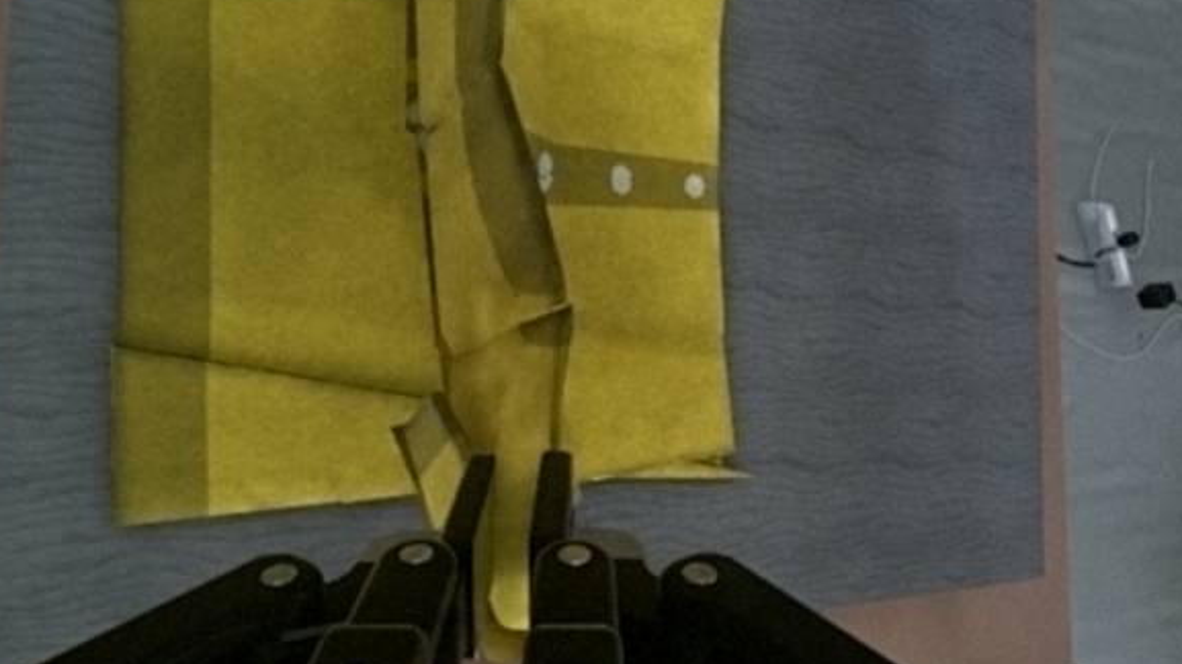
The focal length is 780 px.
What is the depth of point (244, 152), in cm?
27.4
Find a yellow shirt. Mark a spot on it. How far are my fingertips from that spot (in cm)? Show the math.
Where the fingertips would meet: pixel (521, 497), depth ≈ 16.4 cm
Yellow shirt: pixel (361, 193), depth ≈ 29.0 cm
Ahead = object depth − fingertip depth = 29.0 − 16.4 = 12.6 cm
Right of the fingertips ≈ -7.2 cm
Down from the fingertips ≈ -8.0 cm
Straight-line distance = √(ahead² + right² + down²) = √(12.6² + (-7.2)² + (-8.0)²) = 16.6 cm
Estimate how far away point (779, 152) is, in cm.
37.4
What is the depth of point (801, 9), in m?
0.384
